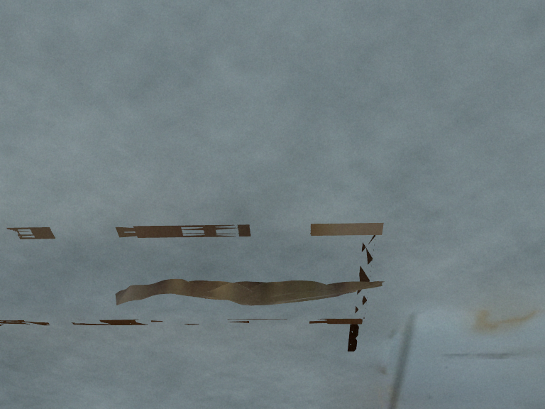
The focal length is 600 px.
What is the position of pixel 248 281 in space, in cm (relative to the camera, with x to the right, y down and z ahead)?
(-4.0, 12.5, 96.6)

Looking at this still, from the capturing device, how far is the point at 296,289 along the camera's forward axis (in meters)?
0.951

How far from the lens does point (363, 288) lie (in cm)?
95.3

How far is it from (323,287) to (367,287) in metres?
0.071

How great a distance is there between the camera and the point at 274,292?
946mm

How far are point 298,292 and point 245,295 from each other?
0.278 ft

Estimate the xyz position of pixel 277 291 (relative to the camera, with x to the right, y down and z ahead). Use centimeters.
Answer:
(0.7, 13.8, 94.7)

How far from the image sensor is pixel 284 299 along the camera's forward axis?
93.4cm

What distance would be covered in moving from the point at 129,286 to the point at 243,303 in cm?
19.9

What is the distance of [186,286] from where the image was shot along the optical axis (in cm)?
95.7

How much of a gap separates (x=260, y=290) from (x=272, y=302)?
1.24 inches

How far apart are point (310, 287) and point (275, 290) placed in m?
0.056

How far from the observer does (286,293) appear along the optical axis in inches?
37.23

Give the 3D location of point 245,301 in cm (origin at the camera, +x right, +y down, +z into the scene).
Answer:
(-4.3, 15.1, 92.9)

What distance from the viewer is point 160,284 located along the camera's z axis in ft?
3.168

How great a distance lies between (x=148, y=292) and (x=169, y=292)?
0.121 feet

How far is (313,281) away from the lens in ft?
3.153

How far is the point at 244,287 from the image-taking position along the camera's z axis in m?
0.950
